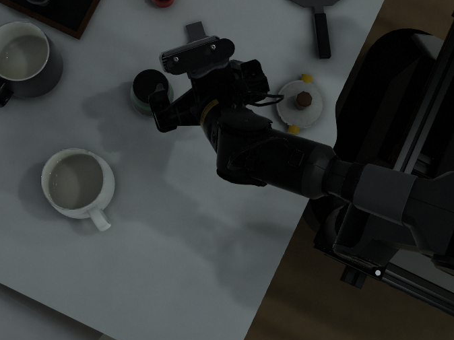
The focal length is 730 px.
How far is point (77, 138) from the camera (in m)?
1.048
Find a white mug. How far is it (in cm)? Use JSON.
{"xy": [81, 170], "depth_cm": 101.2}
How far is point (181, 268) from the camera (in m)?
1.034
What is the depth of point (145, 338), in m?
1.015
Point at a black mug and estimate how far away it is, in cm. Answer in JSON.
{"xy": [15, 62], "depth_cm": 105.1}
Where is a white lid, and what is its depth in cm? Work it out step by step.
Location: (303, 93)
Edges: (288, 83), (311, 125)
Size in the image = √((311 - 288)² + (125 - 83)²) = 48 px
Physical size ≈ 7.0 cm
Distance from the camera = focal length · physical size / size in the image = 730 · 7.0 / 48 = 106.5 cm
